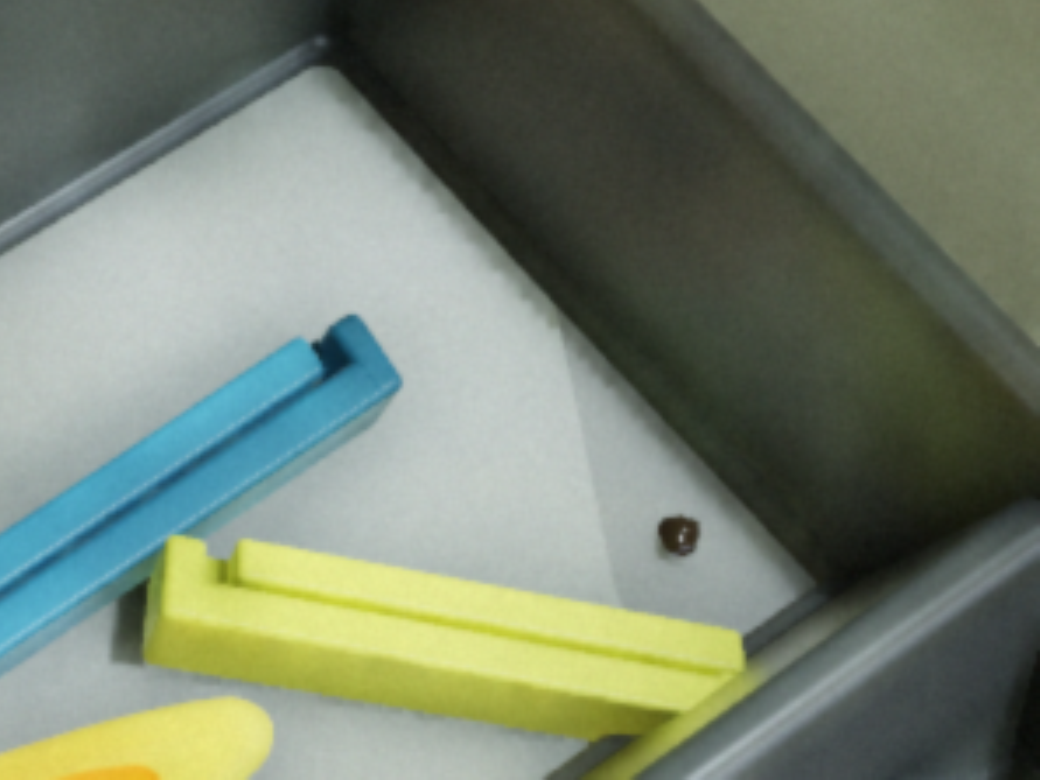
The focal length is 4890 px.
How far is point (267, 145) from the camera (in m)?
0.558
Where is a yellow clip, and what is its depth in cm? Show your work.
Location: (614, 662)
Edge pixels: (429, 713), (453, 577)
Size in the image = √((453 − 429)² + (713 − 577)²) = 138 px
Physical size ≈ 1.5 cm
Depth = focal length × physical size ÷ size in the image = 4890 × 1.5 ÷ 138 = 53.2 cm
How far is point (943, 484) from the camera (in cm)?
51.5
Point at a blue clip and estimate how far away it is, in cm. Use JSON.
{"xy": [117, 522], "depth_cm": 51.7}
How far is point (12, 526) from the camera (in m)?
0.515
